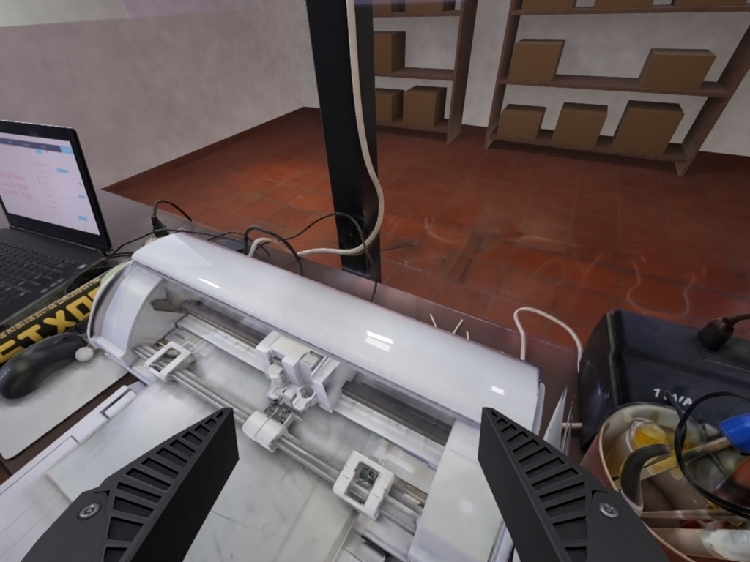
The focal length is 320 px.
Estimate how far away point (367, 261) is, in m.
0.68
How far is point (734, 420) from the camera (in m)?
0.28
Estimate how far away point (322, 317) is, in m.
0.37
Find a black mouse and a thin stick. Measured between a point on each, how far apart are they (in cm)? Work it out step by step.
Black mouse: pixel (21, 378), depth: about 45.6 cm
Thin stick: pixel (688, 515), depth: about 28.5 cm
Gap in the image plane: about 77.6 cm
Depth gap = 45.6 - 28.5 = 17.1 cm
Total distance = sqrt(gap in the image plane^2 + depth gap^2) = sqrt(77.6^2 + 17.1^2) = 79.5 cm
